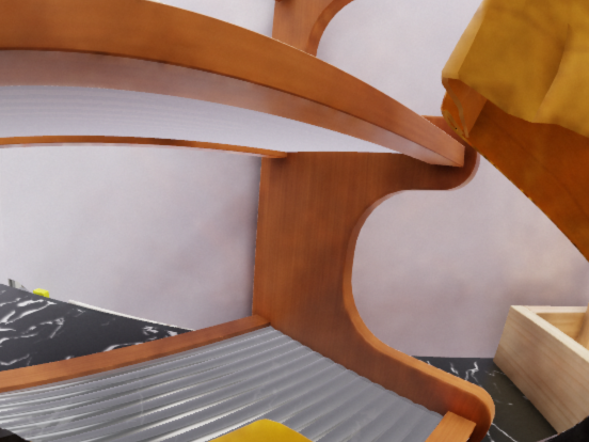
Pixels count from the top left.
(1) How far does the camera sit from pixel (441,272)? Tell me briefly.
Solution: 24.5 centimetres.
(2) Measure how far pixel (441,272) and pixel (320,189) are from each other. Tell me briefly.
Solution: Approximately 13.1 centimetres.
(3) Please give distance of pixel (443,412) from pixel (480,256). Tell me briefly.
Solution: approx 14.8 centimetres
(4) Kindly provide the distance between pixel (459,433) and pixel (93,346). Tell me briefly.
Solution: Approximately 25.3 centimetres.
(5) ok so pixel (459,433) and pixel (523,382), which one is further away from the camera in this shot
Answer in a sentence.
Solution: That would be pixel (523,382).
